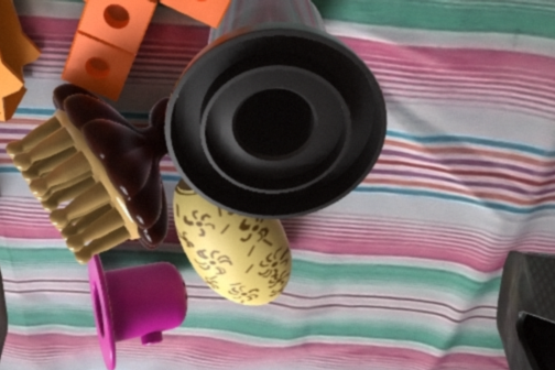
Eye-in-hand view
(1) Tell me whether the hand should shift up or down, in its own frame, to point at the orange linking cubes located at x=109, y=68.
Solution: up
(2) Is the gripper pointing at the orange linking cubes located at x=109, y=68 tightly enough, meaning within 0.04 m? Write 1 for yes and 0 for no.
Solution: 0
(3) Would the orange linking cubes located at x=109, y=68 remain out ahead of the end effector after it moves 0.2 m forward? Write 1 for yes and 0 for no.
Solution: 0
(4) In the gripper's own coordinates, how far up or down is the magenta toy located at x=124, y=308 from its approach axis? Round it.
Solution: 0.08 m down
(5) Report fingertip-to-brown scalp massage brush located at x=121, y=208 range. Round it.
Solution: 0.11 m
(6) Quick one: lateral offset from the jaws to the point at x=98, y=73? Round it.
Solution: 0.05 m left
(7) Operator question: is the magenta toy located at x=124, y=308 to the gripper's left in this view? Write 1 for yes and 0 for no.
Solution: 1
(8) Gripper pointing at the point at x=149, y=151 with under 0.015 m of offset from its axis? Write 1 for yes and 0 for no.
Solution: 0
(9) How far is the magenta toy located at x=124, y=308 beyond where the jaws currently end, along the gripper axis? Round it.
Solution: 0.14 m
